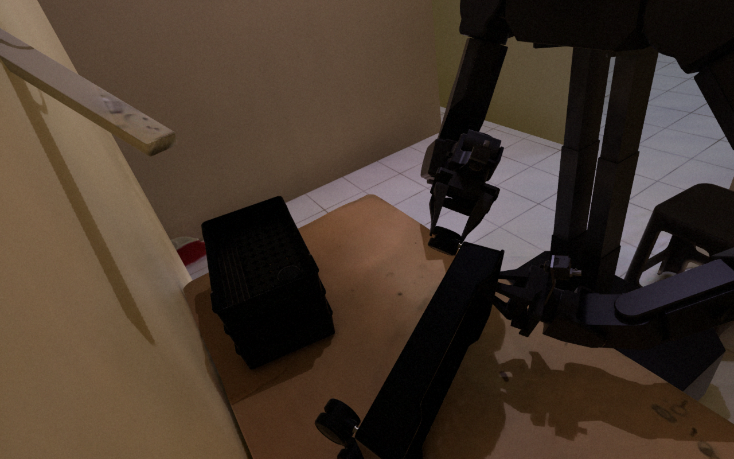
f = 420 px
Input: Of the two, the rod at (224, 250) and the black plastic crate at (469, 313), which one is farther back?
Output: The rod.
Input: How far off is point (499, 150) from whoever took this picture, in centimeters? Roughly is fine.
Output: 70 centimetres.
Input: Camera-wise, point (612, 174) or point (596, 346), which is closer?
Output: Point (596, 346).
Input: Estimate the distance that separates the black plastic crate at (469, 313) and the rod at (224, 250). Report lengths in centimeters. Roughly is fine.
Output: 54 centimetres.
